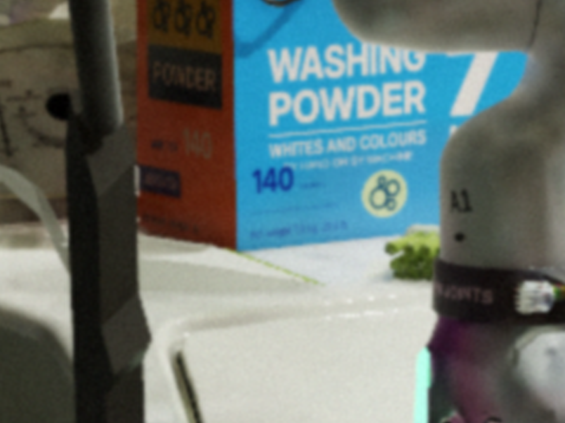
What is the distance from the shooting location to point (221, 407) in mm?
2457

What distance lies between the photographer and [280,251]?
9.142 ft

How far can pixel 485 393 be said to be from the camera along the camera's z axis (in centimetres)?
231.4

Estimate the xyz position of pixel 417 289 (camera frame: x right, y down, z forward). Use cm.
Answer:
(10.0, 5.8, 263.3)

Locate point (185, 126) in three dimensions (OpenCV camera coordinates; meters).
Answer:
(-0.077, -0.068, 2.838)

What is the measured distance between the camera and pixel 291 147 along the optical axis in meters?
2.800

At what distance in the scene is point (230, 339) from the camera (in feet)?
8.286

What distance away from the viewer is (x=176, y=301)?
256.4 centimetres

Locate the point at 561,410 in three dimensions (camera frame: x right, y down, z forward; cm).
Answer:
(17.8, 12.7, 226.8)

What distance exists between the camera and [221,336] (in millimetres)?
2526

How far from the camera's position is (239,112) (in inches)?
109.16

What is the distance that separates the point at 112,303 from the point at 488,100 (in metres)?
0.794

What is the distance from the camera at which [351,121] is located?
9.271ft
